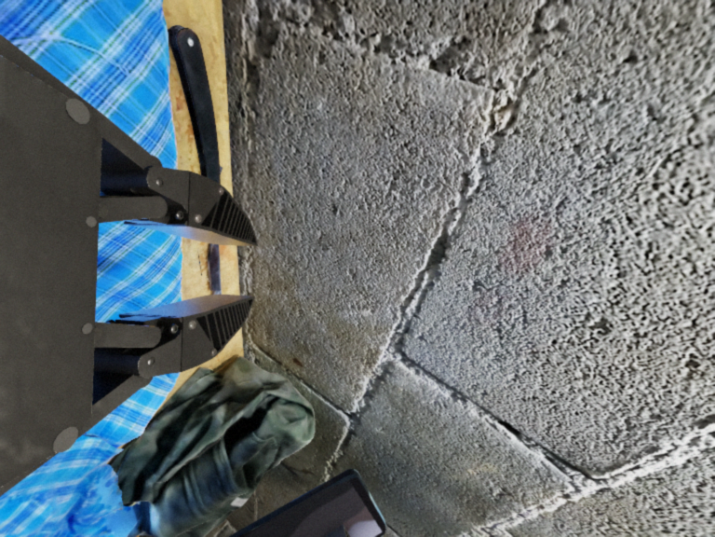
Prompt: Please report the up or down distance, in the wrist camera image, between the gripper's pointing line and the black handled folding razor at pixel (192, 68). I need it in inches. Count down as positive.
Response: -5.8

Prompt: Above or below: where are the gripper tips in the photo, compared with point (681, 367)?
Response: above

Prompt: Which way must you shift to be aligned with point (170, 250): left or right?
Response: left

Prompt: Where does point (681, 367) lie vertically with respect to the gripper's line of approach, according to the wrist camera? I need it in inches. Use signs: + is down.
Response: 2.4

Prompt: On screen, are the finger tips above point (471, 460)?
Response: yes

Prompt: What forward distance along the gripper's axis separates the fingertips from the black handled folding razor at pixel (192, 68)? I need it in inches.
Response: 1.1

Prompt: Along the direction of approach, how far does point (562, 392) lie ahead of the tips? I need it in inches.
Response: 3.1

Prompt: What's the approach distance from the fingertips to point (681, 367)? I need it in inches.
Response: 1.4

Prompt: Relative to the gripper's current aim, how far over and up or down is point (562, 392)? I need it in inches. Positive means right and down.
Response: (9.0, 3.8)

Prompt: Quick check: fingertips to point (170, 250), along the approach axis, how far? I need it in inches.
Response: 3.0

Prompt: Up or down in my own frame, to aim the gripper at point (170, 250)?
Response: up

